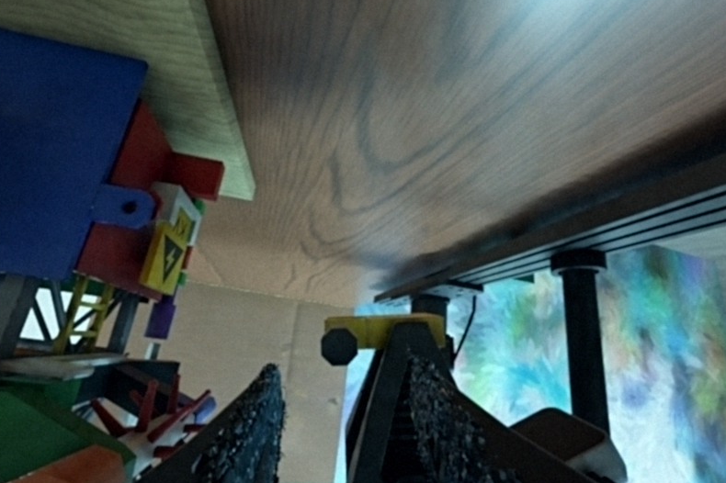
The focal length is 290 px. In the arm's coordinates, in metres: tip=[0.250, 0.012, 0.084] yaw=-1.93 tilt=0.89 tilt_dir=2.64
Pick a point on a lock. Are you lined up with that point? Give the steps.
Lock: pixel (373, 332)
Going straight down, the gripper lands at: (389, 0)
Error right in the image ~ 0.010 m (measured in the arm's xy plane; from this camera angle, the point appears left of the landing spot)
Error up in the image ~ -0.042 m
Image right, in the arm's axes = (cos(yaw), sin(yaw)) = (cos(-1.93), sin(-1.93)) = (-0.352, -0.936)
Image up, in the arm's axes = (-sin(yaw), cos(yaw)) = (0.936, -0.352)
Move = error right * image right + error up * image up = 0.010 * (-0.352, -0.936) + (-0.042) * (0.936, -0.352) = (-0.043, 0.005) m
Goal = tip + move = (0.250, 0.012) + (-0.043, 0.005) = (0.207, 0.017) m
Distance to move = sqrt((-0.043)**2 + 0.005**2) = 0.043 m
Lined up (within 0.02 m)? 0.043 >= 0.02, so no
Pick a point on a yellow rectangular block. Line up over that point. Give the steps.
Yellow rectangular block: pixel (166, 261)
Going straight down, the gripper lands at: (389, 0)
Error right in the image ~ -0.120 m
Error up in the image ~ -0.076 m
Image right, in the arm's axes = (cos(yaw), sin(yaw)) = (cos(-1.93), sin(-1.93)) = (-0.352, -0.936)
Image up, in the arm's axes = (-sin(yaw), cos(yaw)) = (0.936, -0.352)
Move = error right * image right + error up * image up = -0.120 * (-0.352, -0.936) + (-0.076) * (0.936, -0.352) = (-0.029, 0.139) m
Goal = tip + move = (0.250, 0.012) + (-0.029, 0.139) = (0.221, 0.151) m
Distance to move = sqrt((-0.029)**2 + 0.139**2) = 0.142 m
Lined up before moving (within 0.02 m)? 0.142 >= 0.02, so no
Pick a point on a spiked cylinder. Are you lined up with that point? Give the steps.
Spiked cylinder: pixel (148, 439)
Going straight down, the gripper lands at: (389, 0)
Error right in the image ~ -0.081 m
Error up in the image ~ -0.042 m
Image right, in the arm's axes = (cos(yaw), sin(yaw)) = (cos(-1.93), sin(-1.93)) = (-0.352, -0.936)
Image up, in the arm's axes = (-sin(yaw), cos(yaw)) = (0.936, -0.352)
Move = error right * image right + error up * image up = -0.081 * (-0.352, -0.936) + (-0.042) * (0.936, -0.352) = (-0.011, 0.091) m
Goal = tip + move = (0.250, 0.012) + (-0.011, 0.091) = (0.239, 0.103) m
Distance to move = sqrt((-0.011)**2 + 0.091**2) = 0.092 m
Lined up (within 0.02 m)? 0.092 >= 0.02, so no
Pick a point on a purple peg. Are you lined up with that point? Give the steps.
Purple peg: pixel (163, 322)
Going straight down, the gripper lands at: (389, 0)
Error right in the image ~ -0.137 m
Error up in the image ~ -0.114 m
Image right, in the arm's axes = (cos(yaw), sin(yaw)) = (cos(-1.93), sin(-1.93)) = (-0.352, -0.936)
Image up, in the arm's axes = (-sin(yaw), cos(yaw)) = (0.936, -0.352)
Move = error right * image right + error up * image up = -0.137 * (-0.352, -0.936) + (-0.114) * (0.936, -0.352) = (-0.058, 0.168) m
Goal = tip + move = (0.250, 0.012) + (-0.058, 0.168) = (0.192, 0.180) m
Distance to move = sqrt((-0.058)**2 + 0.168**2) = 0.178 m
Lined up (within 0.02 m)? 0.178 >= 0.02, so no
